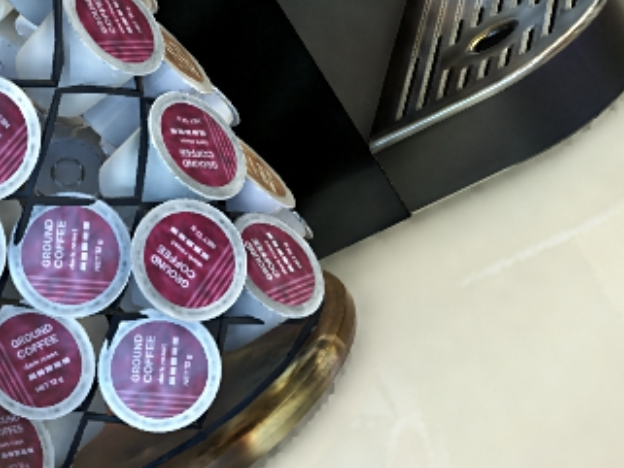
Q: Depth estimate for the point at column 290, row 298, please.
A: The depth is 1.40 m.
Q: How far does the camera sit from the coffee pod at column 185, row 259?
A: Looks like 1.37 m.
Q: What distance separates the coffee pod at column 185, row 259 from the point at column 290, row 298?
A: The distance is about 0.06 m.
Q: distance camera the point at column 424, row 133
A: It's roughly 1.51 m from the lens.
Q: How far is the point at column 354, row 133 from the point at column 269, row 202?
A: Roughly 0.11 m.
Q: So how far away from us is the point at column 269, row 202 in this picture?
A: It's about 1.42 m away.
Q: What's the range from the camera to the point at column 354, row 133?
A: 1.52 m, roughly.
Q: Find the real distance, not the image one, between the point at column 576, row 111 and the point at column 424, row 133.
A: Estimated: 0.07 m.
